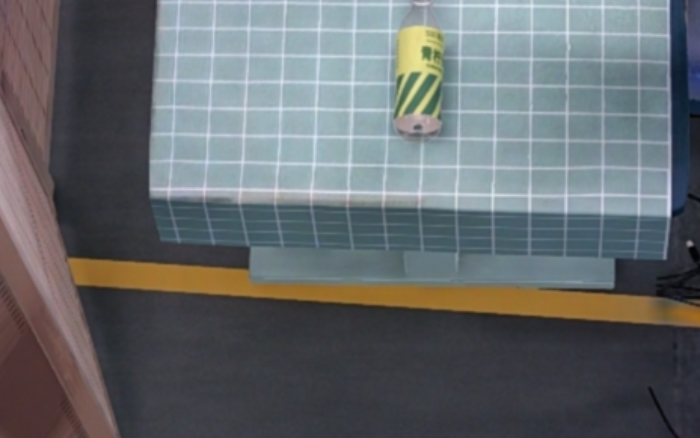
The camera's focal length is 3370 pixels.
Prompt: Can you tell how far the spot at (264,89) is from the camera? Report lengths in m.
Response: 4.49

Prompt: Can you tell how far the spot at (100,428) is from the camera? Report lengths in m.
Response: 4.81

Prompt: Can you tell how far the spot at (675,73) is from the camera? Report lengths in m.
Response: 4.48

Prompt: Can you tell how far the spot at (486,59) is from the camera? Report lengths in m.
Response: 4.49

